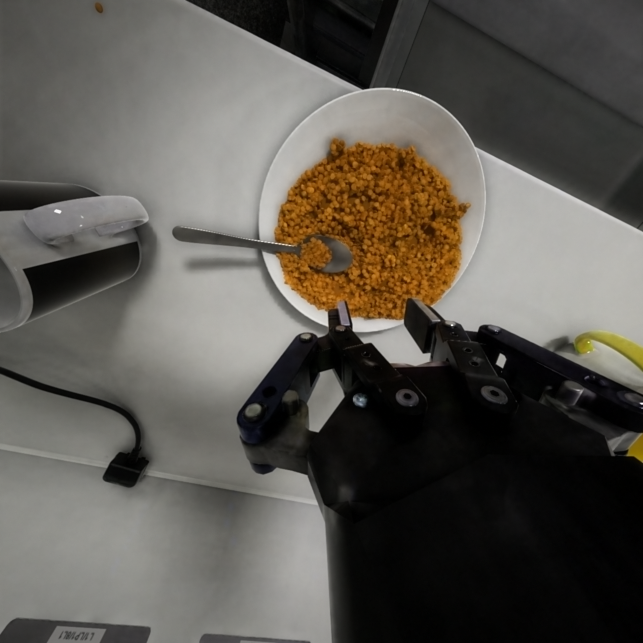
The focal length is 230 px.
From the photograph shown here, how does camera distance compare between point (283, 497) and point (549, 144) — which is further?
point (283, 497)

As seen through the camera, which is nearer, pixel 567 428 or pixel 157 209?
pixel 567 428

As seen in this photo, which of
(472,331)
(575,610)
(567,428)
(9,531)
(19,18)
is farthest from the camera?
(9,531)

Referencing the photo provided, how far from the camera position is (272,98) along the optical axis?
0.168 metres

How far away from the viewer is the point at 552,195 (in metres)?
0.198

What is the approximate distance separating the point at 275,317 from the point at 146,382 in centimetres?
20.3

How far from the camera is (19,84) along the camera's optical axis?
0.164 meters

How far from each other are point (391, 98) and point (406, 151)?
0.034 metres

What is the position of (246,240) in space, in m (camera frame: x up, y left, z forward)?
(0.067, 0.062, 0.191)

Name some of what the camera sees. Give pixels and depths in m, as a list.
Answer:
- metal spoon (183,232): 0.179 m

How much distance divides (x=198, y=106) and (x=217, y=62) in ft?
0.099

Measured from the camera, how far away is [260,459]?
76 millimetres

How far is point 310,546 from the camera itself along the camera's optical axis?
1.290 feet

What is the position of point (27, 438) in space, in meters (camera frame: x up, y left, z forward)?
(-0.183, 0.459, 0.358)

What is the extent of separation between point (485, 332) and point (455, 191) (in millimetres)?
138

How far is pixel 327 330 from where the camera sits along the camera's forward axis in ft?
0.864

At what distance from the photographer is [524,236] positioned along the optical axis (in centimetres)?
21.4

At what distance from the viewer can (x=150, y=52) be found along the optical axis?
157 millimetres
